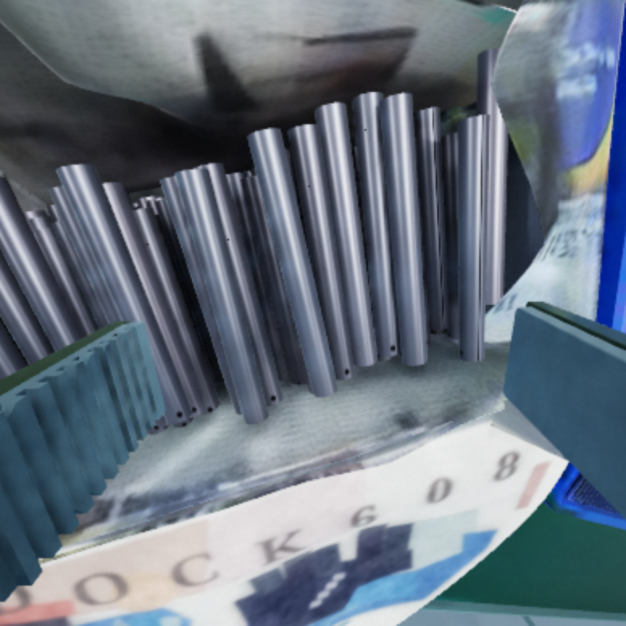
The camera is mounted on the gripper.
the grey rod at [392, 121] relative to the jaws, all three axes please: Right: 3.2 cm, up: 7.2 cm, forward: 11.3 cm.
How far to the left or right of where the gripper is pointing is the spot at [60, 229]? Left: 14.0 cm.
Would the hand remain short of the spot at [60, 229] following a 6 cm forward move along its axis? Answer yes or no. Yes.
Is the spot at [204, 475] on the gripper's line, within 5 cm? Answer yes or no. No.
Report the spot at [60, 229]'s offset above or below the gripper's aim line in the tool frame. Up: 2.4 cm.
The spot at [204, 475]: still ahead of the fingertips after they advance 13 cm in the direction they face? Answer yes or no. No.
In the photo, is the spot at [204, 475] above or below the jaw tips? Below.
